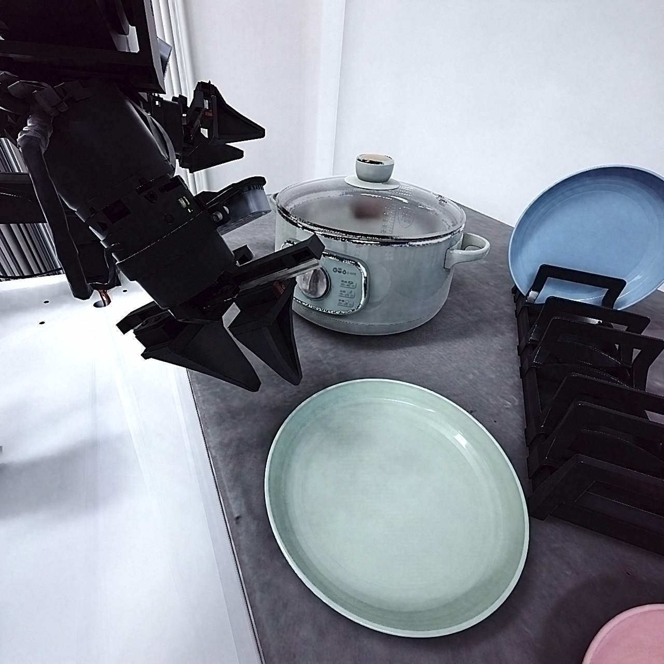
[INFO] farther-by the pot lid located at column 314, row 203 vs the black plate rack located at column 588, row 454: 0.08 m
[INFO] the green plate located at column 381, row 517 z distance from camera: 0.26 m
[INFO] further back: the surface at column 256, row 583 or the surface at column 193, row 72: the surface at column 193, row 72
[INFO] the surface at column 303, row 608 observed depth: 0.22 m
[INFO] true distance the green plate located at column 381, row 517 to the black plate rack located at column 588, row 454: 0.20 m
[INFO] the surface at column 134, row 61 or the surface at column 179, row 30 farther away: the surface at column 179, row 30
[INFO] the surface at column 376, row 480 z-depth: 0.28 m
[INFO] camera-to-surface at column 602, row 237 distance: 0.47 m
